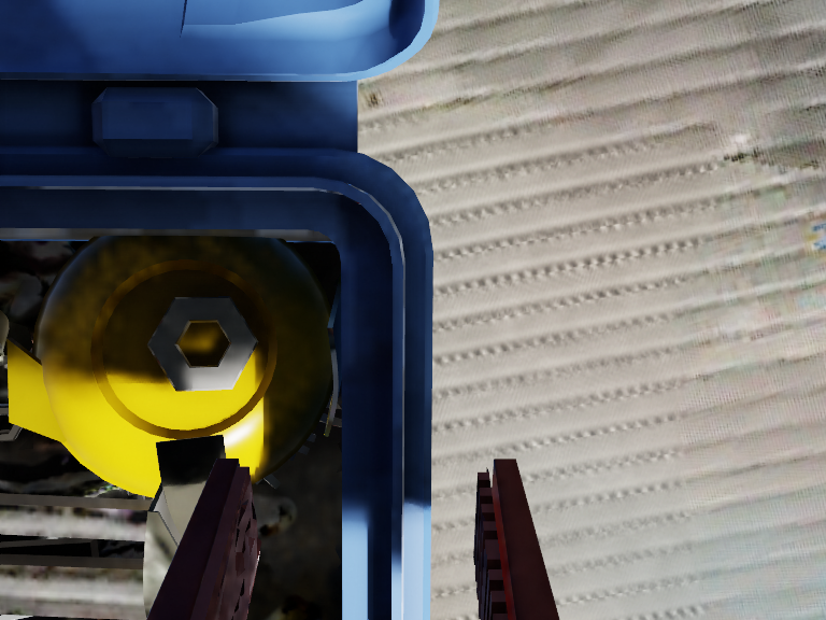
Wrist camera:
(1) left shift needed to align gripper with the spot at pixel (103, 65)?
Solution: yes
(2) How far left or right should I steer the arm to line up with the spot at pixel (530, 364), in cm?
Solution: Best guess: 4.8 centimetres to the right.
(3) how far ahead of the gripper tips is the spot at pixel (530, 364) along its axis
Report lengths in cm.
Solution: The spot at pixel (530, 364) is 11.8 centimetres ahead.
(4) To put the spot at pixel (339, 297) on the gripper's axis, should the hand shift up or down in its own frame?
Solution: Move the gripper up.
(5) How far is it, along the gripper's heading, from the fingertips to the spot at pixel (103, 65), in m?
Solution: Estimated 0.036 metres.
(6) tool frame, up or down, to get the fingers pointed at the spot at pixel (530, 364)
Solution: Go down.
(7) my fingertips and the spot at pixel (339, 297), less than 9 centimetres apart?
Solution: yes
